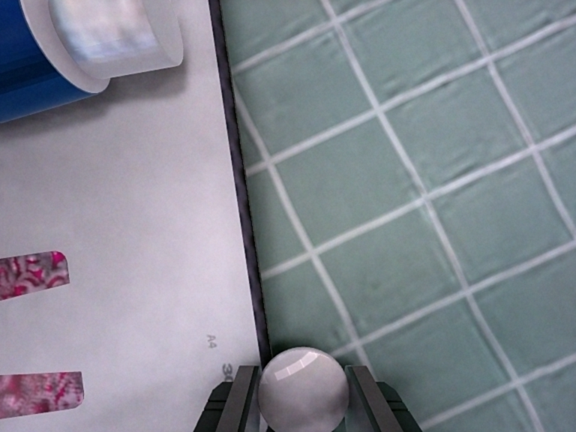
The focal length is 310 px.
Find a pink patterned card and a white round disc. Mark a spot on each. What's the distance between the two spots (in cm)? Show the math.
Pink patterned card: at (63, 391), depth ≈ 11.2 cm
White round disc: at (313, 379), depth ≈ 9.7 cm
Gap in the image plane ≈ 8.9 cm
Depth gap = 11.2 − 9.7 = 1.5 cm
Straight-line distance = √(gap in the image plane² + depth gap²) = √(8.9² + 1.5²) = 9.0 cm
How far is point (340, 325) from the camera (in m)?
0.118
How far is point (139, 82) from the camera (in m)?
0.114
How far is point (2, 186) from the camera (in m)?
0.114
